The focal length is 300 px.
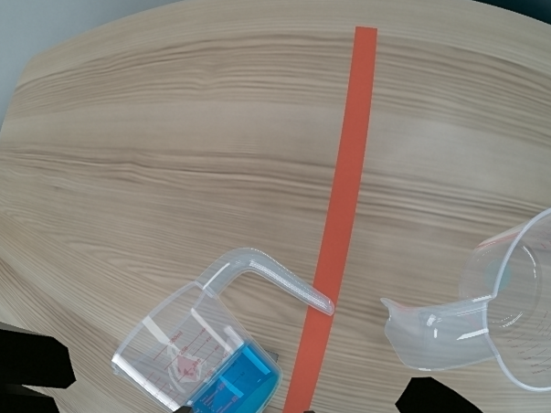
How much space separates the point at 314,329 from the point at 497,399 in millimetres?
166

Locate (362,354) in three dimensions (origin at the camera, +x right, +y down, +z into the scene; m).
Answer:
(0.063, 0.107, 0.191)

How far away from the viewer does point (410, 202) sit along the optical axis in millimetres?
198

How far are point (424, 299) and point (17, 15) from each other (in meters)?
0.946

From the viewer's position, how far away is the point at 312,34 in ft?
0.787

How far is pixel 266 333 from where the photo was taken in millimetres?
213

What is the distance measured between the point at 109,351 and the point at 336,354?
9.15 inches

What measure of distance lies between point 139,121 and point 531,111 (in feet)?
1.212

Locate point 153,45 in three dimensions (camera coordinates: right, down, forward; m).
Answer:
(-0.142, -0.191, 0.296)

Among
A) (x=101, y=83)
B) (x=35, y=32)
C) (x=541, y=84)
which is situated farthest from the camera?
(x=35, y=32)

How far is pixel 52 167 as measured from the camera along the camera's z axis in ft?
1.056

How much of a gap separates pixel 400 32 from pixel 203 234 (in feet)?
0.808

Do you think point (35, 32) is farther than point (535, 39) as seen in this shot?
Yes

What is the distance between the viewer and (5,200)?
1.195 ft

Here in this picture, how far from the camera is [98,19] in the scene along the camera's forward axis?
23.72 inches

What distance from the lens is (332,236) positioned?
211 mm

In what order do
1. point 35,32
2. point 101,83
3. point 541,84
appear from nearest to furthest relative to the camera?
point 541,84, point 101,83, point 35,32

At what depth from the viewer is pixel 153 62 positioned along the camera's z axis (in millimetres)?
291

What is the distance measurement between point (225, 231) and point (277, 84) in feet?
0.431

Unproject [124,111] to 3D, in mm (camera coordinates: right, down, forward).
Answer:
(-167, -107, 291)

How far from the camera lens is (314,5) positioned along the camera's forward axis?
245 mm

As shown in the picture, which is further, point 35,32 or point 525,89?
point 35,32

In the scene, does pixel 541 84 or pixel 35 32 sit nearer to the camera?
pixel 541 84
